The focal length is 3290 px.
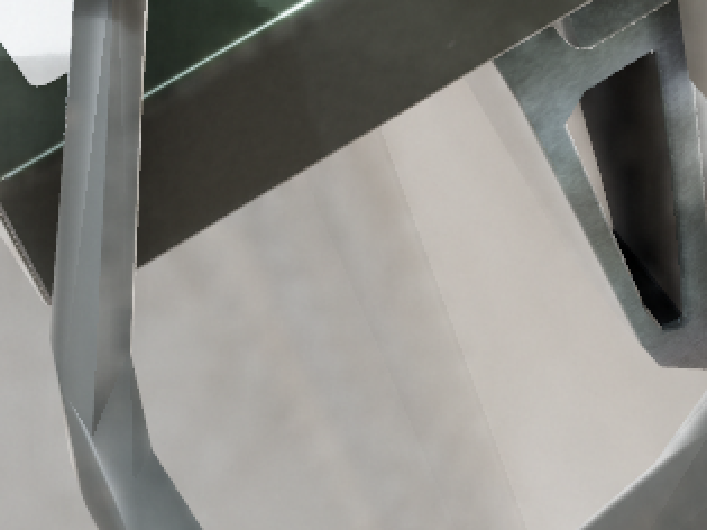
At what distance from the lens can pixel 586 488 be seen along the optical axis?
15.81 inches

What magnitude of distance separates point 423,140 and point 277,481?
115 mm

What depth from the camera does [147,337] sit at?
0.439 meters

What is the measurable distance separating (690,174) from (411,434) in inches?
8.50

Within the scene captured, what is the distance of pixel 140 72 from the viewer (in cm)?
17.8

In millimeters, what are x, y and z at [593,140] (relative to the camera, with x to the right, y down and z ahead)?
(20, -10, 276)

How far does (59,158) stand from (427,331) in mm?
245

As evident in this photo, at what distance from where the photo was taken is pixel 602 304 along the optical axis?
1.074 feet

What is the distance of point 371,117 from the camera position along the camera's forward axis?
0.692 ft

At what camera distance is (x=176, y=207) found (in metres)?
0.207

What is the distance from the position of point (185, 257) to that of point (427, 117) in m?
0.079

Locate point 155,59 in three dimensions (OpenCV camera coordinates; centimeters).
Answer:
(-1.2, -1.2, 20.1)

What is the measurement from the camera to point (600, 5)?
22.1 cm

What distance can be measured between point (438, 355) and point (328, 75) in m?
0.242

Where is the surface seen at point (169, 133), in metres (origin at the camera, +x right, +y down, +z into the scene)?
(-0.011, -0.008, 0.202)

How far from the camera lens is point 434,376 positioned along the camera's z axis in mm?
453

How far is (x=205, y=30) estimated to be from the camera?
20.1 centimetres
